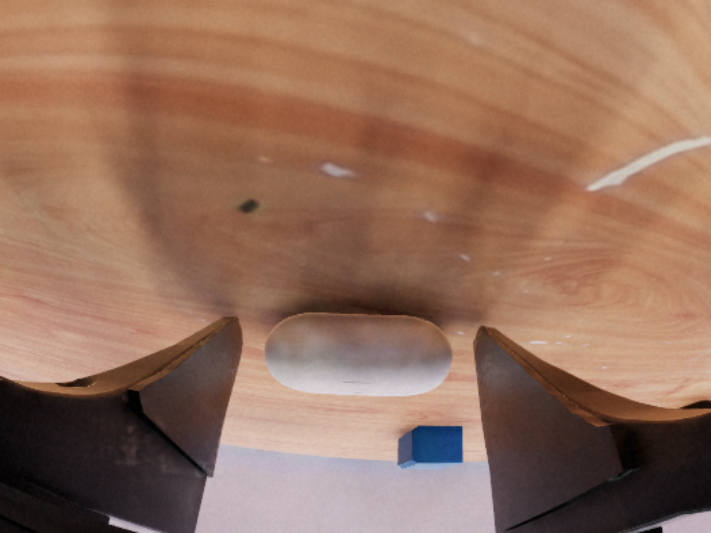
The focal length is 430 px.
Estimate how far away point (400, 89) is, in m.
0.07
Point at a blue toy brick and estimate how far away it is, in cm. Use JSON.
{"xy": [414, 453], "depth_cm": 31.7}
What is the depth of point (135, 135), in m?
0.08
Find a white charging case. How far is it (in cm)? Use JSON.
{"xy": [406, 340], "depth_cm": 13.4}
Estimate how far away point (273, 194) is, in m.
0.10
